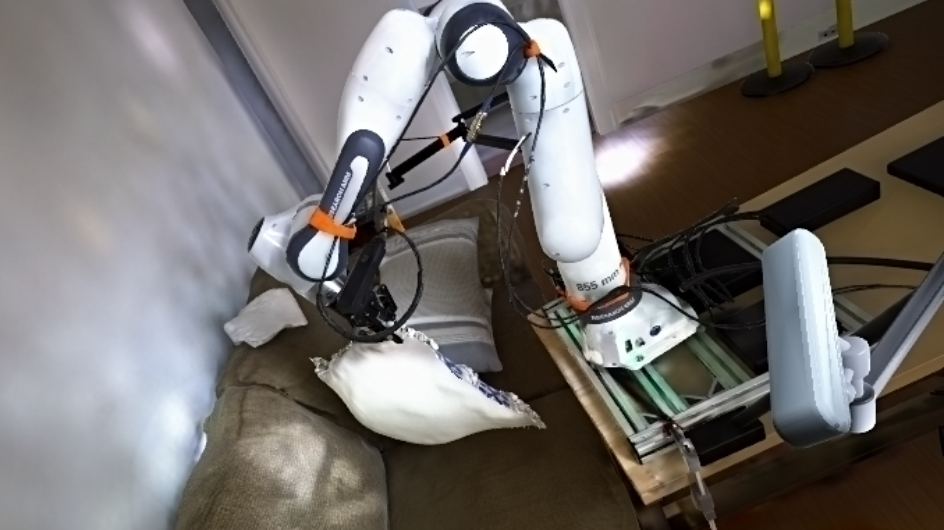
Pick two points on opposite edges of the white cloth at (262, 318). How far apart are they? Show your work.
Actual span ≈ 22.9 cm
Edges: (228, 334), (296, 303)
Span in pixels = √((296 - 228)² + (334 - 303)²) = 75 px
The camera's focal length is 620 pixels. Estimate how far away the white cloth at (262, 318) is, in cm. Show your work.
Depth = focal length · actual span / span in pixels = 620 · 22.9 / 75 = 189.3 cm
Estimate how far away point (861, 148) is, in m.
1.428
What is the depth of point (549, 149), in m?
0.956
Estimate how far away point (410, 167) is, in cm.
154.6
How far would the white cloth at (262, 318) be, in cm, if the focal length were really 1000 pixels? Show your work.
Depth = focal length · actual span / span in pixels = 1000 · 22.9 / 75 = 305.3 cm
